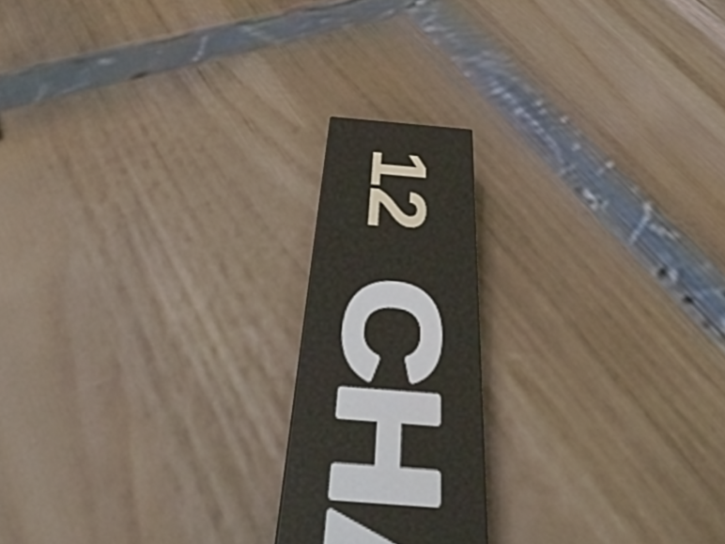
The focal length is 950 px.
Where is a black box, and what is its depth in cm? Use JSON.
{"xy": [390, 507], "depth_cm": 19.5}
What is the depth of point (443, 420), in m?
0.21
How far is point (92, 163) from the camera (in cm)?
28.9
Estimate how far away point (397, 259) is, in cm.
24.4
